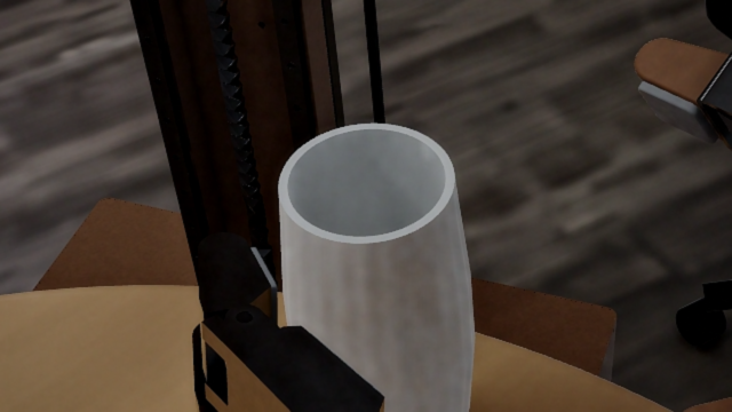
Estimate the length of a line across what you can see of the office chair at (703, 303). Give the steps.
Real size ≈ 7.9 cm
Opposite edges: (703, 282), (703, 344)
Size in pixels = 344 - 282 = 62 px
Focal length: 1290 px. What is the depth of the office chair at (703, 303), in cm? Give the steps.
Distance from the camera = focal length · real size / size in pixels = 1290 · 7.9 / 62 = 164.4 cm
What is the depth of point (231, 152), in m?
1.103
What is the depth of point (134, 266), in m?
1.352
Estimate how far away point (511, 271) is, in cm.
173.0
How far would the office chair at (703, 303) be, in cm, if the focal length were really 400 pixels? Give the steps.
Distance from the camera = focal length · real size / size in pixels = 400 · 7.9 / 62 = 51.0 cm
